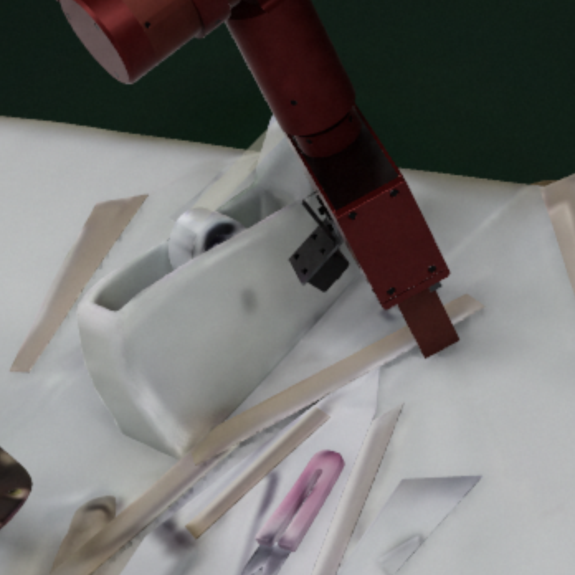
**I'd like to know the distance between the pink thread snips at 326,466 and the tan strip at 251,422. [millimeters]**
76 millimetres

**Looking at this photo, what's the depth of pixel 410,546? [millimeters]**
1146 millimetres

**Tell me the distance between the camera and the flat translucent sheet at 402,514. [millimeters]**
1165 millimetres

**What is the direct line distance between the flat translucent sheet at 402,514 and pixel 559,212? [millimeters]**
239 millimetres

